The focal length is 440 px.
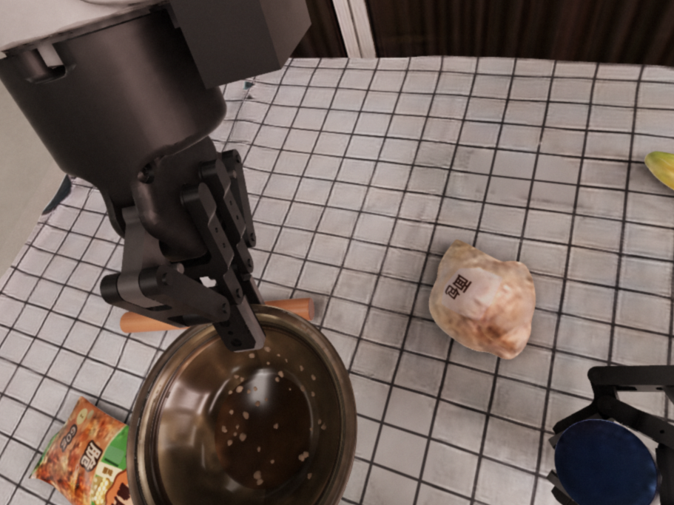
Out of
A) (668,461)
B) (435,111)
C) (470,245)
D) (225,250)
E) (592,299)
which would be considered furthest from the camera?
(435,111)

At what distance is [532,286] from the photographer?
43.3cm

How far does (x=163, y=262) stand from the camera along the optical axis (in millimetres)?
183

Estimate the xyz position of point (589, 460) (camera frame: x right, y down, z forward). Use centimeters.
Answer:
(14.3, 11.8, 24.6)

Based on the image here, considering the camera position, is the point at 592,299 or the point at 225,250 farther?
the point at 592,299

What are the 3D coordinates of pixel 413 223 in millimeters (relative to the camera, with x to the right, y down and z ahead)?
(91, -34, 516)

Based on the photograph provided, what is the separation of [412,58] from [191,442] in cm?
55.9

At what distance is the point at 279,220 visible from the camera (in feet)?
1.861

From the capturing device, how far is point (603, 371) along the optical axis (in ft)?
0.931

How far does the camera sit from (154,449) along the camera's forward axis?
24.9 cm

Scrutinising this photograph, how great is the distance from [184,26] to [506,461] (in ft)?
1.360

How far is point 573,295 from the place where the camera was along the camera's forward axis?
439mm

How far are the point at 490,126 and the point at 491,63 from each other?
94 millimetres

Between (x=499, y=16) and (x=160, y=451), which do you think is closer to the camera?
(x=160, y=451)

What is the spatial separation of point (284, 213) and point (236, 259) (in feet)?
1.088

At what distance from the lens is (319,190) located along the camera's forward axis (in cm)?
57.0

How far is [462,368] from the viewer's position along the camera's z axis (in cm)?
43.7
